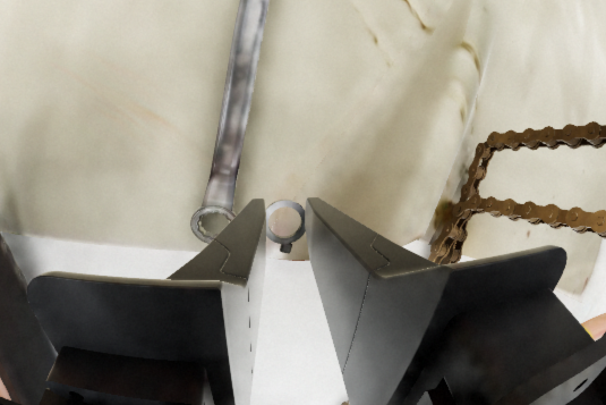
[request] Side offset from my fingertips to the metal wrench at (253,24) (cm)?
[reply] left: 0.9
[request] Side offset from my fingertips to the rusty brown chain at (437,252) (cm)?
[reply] right: 9.1
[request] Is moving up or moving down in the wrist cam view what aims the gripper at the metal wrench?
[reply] up
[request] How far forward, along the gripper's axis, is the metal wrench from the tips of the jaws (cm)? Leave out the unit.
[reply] 5.3
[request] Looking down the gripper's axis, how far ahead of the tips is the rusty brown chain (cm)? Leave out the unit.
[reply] 3.1
